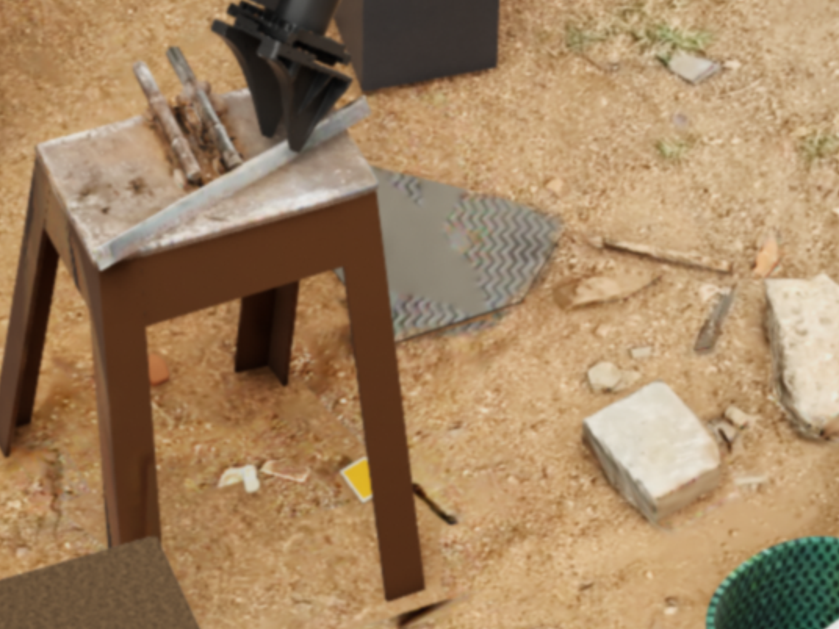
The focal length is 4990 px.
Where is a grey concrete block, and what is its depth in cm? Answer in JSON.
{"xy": [683, 451], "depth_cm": 460.5}
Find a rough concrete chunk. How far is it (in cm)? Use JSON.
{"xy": [819, 318], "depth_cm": 471.6}
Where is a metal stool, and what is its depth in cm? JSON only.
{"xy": [157, 171], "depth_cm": 429.7}
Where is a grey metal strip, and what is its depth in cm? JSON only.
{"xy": [213, 190], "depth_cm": 426.0}
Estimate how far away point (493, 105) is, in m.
4.969
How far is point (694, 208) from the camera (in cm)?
486.3
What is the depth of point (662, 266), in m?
4.813
